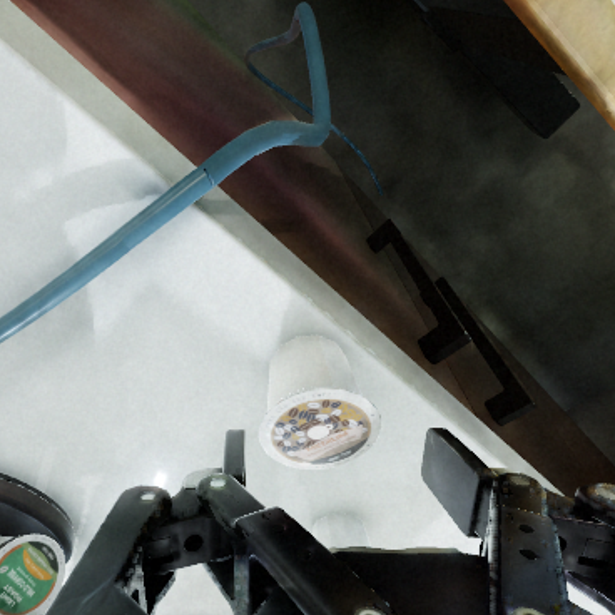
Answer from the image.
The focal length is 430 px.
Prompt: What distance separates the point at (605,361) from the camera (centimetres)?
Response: 147.8 cm

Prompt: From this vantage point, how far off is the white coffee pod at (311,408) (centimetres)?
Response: 16.6 cm

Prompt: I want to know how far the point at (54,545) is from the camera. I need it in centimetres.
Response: 21.4 cm

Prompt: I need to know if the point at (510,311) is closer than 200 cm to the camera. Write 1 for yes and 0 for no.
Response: 1

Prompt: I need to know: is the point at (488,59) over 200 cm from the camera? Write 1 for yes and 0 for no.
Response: 0

